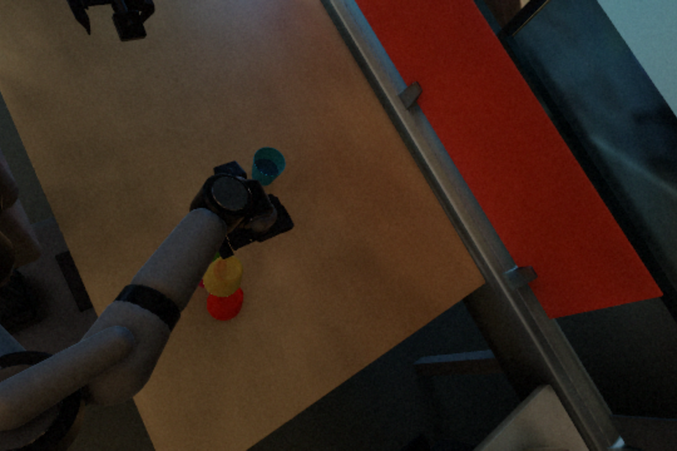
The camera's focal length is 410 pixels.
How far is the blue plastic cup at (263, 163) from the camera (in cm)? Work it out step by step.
Physical size: about 7.7 cm
Edge pixels: (254, 154), (276, 176)
Apparent size = sqrt((276 - 254)^2 + (176 - 154)^2) = 31 px
Depth = focal length * physical size / apparent size = 410 * 7.7 / 31 = 101.8 cm
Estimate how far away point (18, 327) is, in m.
1.163
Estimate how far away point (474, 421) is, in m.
1.883
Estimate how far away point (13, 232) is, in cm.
66.9
